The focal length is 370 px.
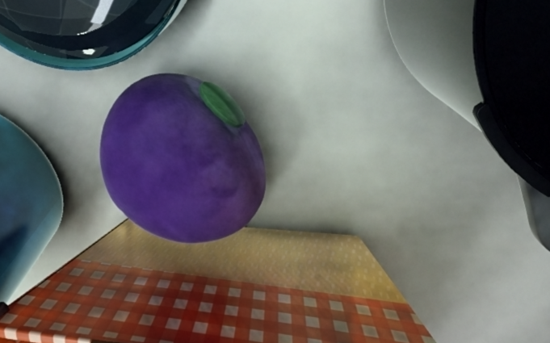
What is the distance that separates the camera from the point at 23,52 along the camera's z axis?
0.142 metres

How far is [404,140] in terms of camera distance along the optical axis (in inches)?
7.64

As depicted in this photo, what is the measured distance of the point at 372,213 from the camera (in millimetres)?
218

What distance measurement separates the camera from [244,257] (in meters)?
0.190

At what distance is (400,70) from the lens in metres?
0.176

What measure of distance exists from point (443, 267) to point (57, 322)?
210mm

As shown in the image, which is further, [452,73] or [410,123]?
[410,123]

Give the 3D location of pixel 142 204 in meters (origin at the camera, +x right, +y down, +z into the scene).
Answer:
(-0.054, 0.013, 0.139)

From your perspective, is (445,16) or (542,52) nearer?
(445,16)

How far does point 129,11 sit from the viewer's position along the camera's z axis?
126 mm

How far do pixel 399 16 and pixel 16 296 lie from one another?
0.325 m

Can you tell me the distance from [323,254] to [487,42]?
11.8 centimetres

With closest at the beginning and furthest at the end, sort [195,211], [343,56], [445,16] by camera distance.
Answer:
[445,16] → [195,211] → [343,56]

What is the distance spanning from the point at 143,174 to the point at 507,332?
10.16 inches

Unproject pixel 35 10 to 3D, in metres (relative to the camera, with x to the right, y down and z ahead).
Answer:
(-0.092, -0.062, 0.124)

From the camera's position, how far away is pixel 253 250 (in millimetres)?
198

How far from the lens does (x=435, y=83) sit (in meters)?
0.123

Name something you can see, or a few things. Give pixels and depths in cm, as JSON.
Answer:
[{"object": "purple plush toy", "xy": [199, 155], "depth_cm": 13.4}]
